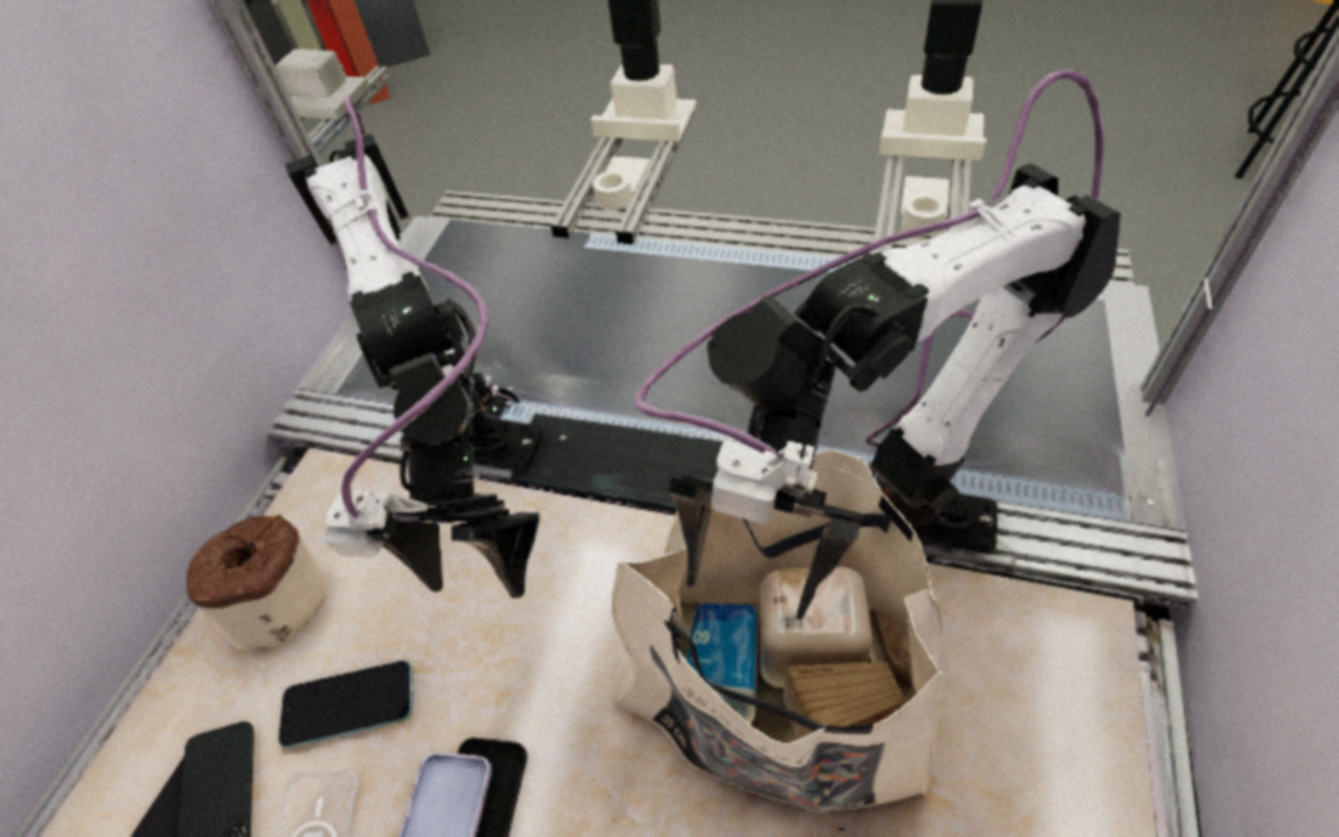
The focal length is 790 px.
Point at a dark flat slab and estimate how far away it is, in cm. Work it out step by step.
Position in the image: (231, 782)
Edges: (181, 778), (252, 780)
Apparent span = √((252 − 181)² + (780 − 778)²) = 71 px
True span ≈ 7.8 cm
Depth = focal length × true span / apparent span = 790 × 7.8 / 71 = 86.8 cm
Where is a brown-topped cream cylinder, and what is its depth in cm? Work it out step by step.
Position in the image: (276, 567)
Edges: (214, 535), (304, 625)
Apparent span = √((304 − 214)² + (625 − 535)²) = 127 px
True span ≈ 15.1 cm
Depth = focal length × true span / apparent span = 790 × 15.1 / 127 = 93.9 cm
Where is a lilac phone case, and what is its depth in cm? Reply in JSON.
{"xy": [441, 794], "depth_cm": 81.6}
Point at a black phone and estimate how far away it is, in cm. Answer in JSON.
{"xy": [157, 823], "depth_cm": 82.6}
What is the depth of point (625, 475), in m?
1.07
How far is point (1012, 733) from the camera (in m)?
0.82
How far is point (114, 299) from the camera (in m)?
0.92
